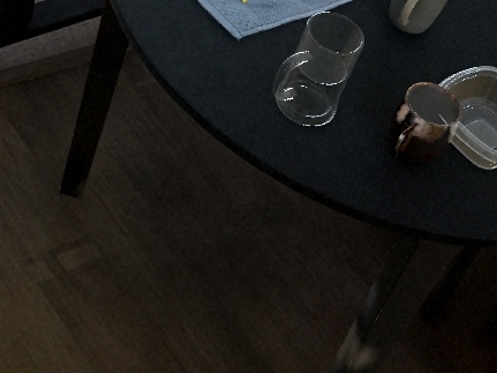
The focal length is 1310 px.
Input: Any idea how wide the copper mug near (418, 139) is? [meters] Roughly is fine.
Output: ~0.1 m.
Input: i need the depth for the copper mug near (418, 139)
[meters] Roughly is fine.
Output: ~1.9 m.
